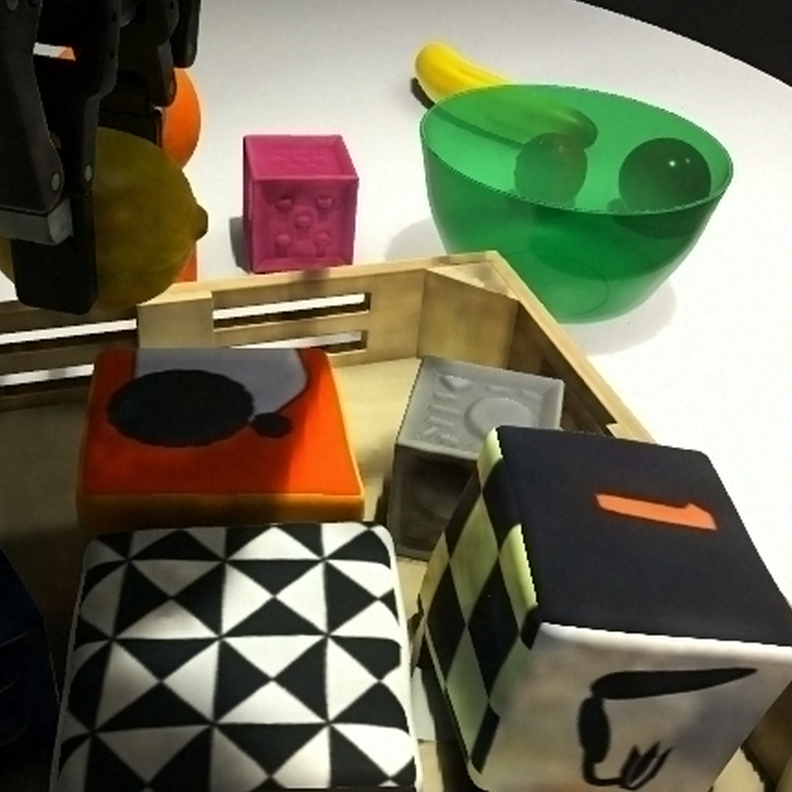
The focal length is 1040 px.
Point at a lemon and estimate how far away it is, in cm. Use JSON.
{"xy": [140, 185], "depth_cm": 28.6}
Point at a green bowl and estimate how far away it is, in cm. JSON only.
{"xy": [582, 199], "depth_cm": 58.6}
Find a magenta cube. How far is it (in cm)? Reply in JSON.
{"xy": [277, 181], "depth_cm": 51.8}
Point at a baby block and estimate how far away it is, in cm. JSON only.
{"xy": [597, 669], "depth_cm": 25.6}
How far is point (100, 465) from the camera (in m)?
0.286
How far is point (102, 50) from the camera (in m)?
0.248
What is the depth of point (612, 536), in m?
0.272
